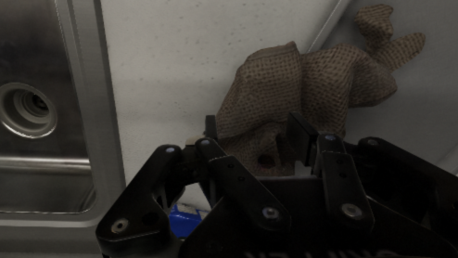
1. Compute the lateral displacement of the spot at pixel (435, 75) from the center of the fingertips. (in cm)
25.5 to the right
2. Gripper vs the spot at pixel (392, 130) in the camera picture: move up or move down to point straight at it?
down
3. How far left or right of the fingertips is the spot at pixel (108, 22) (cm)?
14.3 to the left
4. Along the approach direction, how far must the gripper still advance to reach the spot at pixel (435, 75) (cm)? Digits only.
12.9
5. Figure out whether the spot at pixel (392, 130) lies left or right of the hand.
right
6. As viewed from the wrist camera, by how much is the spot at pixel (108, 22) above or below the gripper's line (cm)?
6.7 up
